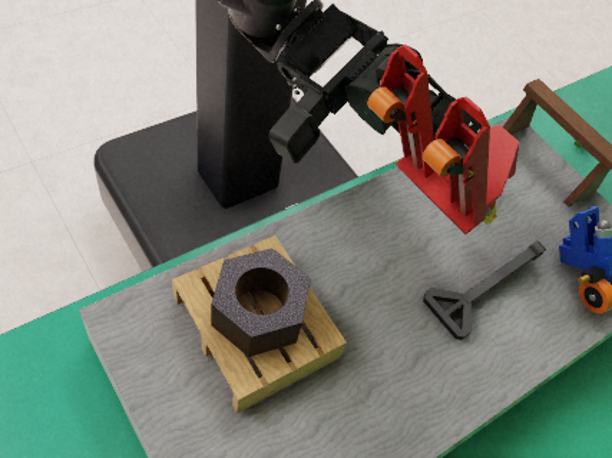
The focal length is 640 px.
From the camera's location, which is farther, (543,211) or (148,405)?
(543,211)

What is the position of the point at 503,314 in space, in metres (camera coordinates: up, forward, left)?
(-0.096, 0.711, -0.222)

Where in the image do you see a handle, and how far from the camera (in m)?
(473, 294), 0.701 m

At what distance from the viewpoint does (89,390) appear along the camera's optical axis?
0.68 metres

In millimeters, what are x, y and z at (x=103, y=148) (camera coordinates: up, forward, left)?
(200, 1580, 500)

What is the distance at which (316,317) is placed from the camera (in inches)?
25.05

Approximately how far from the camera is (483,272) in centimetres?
73.9

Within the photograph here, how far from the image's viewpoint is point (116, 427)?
0.67 metres

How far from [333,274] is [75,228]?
1.23 metres

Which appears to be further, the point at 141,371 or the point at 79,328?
the point at 79,328

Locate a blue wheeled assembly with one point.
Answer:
[596,249]

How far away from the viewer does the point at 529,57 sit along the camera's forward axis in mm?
2436

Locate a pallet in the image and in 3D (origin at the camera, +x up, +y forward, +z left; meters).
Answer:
(330, 341), at (-0.110, 0.623, -0.024)

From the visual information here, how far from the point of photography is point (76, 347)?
0.71 metres

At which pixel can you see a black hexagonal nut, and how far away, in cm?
(277, 278), 61.6 cm

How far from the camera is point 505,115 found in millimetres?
1018

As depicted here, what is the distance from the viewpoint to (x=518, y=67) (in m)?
2.39

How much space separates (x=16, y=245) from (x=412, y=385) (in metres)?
1.37

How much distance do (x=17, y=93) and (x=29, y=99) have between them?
44 mm

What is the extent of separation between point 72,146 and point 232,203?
2.217 ft

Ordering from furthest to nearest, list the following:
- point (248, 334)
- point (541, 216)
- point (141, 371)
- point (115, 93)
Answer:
point (115, 93), point (541, 216), point (141, 371), point (248, 334)
